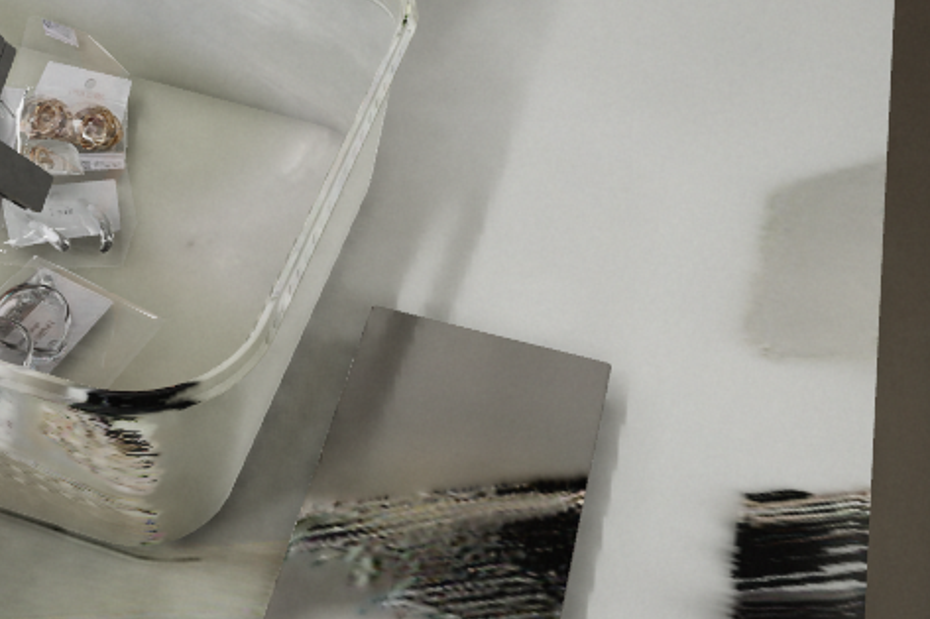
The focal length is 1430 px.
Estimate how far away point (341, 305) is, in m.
0.654
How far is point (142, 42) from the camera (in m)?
0.722
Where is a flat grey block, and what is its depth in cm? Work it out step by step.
Pixel: (441, 482)
Opposite edges: (309, 487), (571, 560)
Size in the image = √((571 - 309)² + (560 - 487)²) = 272 px
True size ≈ 10.6 cm
Depth = focal length × true size / size in the image = 1430 × 10.6 / 272 = 55.7 cm
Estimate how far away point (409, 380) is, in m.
0.600
